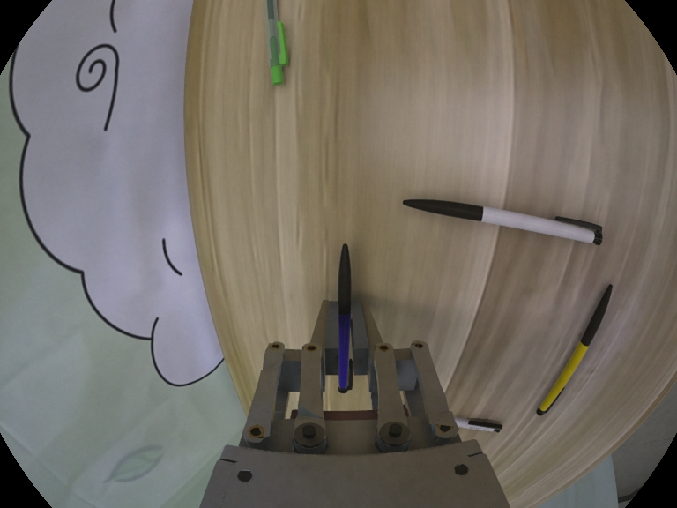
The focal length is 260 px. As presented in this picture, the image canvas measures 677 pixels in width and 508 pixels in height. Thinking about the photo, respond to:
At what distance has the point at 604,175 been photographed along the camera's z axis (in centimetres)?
10.2

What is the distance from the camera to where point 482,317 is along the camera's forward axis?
0.17 m

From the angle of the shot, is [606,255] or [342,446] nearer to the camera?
[342,446]

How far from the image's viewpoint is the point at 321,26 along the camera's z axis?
0.471 ft

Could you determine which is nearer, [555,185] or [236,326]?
[555,185]

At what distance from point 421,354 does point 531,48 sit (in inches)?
7.63

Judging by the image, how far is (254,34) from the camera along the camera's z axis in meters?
0.16

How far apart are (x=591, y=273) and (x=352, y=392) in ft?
0.83

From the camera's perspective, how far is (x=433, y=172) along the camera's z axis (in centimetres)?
15.5

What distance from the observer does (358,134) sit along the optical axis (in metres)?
0.17

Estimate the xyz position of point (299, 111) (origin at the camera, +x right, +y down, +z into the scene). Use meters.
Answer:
(-0.029, -0.107, 0.177)

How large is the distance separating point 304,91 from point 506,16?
15.5 centimetres

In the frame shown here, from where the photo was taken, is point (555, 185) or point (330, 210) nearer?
point (555, 185)

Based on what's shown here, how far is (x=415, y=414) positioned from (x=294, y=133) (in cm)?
19.9

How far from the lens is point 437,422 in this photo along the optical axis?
0.249 feet

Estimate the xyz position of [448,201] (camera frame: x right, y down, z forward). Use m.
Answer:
(0.068, -0.033, 0.152)

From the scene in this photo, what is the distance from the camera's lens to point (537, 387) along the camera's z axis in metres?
0.17
